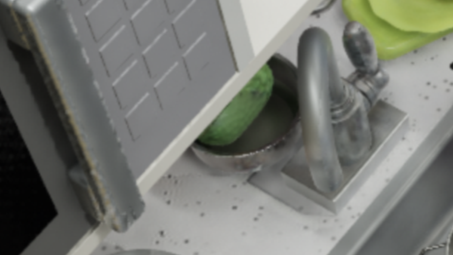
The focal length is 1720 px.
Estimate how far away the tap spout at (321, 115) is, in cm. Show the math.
True size ~ 10.1 cm
Edges: (321, 28), (321, 189)
Size in pixels = 189 - 28 = 161 px
Depth = focal length * true size / size in pixels = 1720 * 10.1 / 161 = 107.9 cm
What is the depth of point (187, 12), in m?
0.850
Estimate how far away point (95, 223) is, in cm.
87.0
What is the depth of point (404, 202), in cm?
120.3
